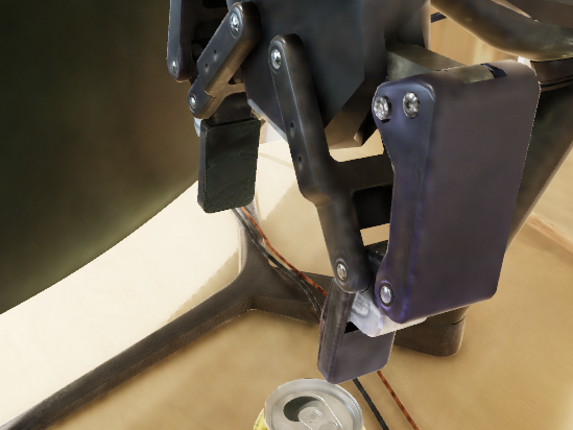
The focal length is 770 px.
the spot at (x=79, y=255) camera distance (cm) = 51.1
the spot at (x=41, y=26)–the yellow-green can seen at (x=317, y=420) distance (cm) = 25.5
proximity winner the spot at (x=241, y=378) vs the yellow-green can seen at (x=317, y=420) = yellow-green can seen at (x=317, y=420)
